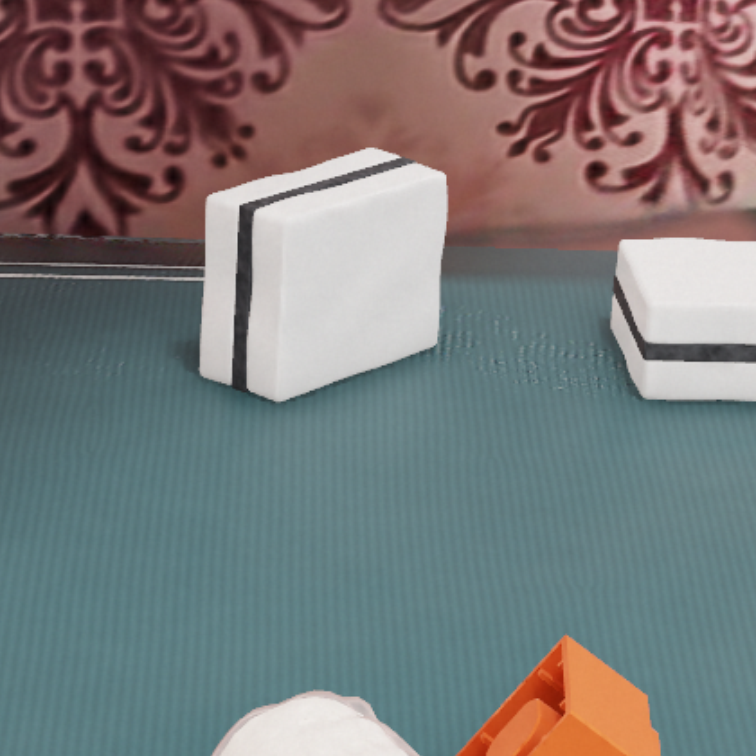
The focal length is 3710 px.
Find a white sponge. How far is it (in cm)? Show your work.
Pixel: (301, 258)
Edge pixels: (318, 386), (328, 160)
Span in the image = √((328 − 318)² + (386 − 160)²) = 226 px
Physical span ≈ 5.6 cm
Distance = focal length × physical span / span in the image = 3710 × 5.6 / 226 = 91.9 cm
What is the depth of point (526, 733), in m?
0.64
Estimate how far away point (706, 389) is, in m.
0.88
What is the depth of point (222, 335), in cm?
86.3
